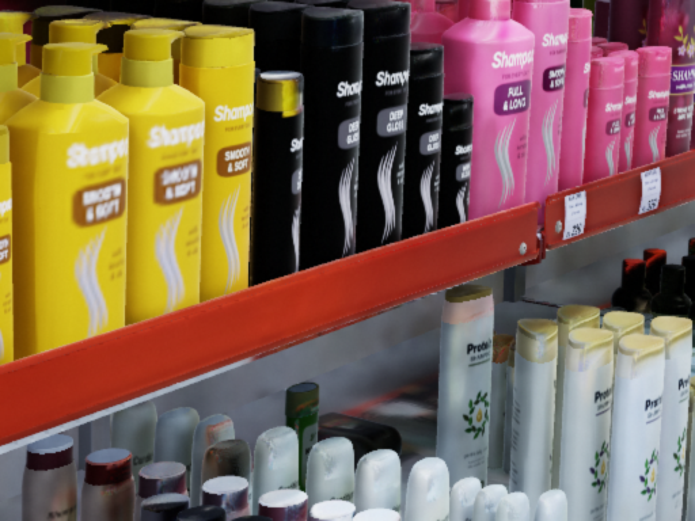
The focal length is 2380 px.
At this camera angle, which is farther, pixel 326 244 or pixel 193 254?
pixel 326 244

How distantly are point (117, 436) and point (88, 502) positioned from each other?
143 mm

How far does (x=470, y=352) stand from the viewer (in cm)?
224.4

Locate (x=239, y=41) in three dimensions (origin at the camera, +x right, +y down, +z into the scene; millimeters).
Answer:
(-74, -151, 1637)

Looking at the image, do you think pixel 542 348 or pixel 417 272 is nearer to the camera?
pixel 417 272

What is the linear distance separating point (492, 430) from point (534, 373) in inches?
11.79

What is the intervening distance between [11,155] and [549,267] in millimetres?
1760

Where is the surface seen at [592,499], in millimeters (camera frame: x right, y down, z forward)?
(218, 213, 2118)

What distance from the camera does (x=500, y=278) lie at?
10.109 feet

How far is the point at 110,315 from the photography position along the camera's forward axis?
5.088 feet

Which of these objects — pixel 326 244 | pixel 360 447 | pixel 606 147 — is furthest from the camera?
pixel 360 447

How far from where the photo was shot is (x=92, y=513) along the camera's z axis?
6.159 ft

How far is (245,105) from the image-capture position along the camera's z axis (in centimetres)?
165.2

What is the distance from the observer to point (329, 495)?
1932 millimetres

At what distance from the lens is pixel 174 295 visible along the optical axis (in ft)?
5.276

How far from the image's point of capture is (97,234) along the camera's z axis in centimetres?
152.5

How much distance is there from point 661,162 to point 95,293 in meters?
0.855
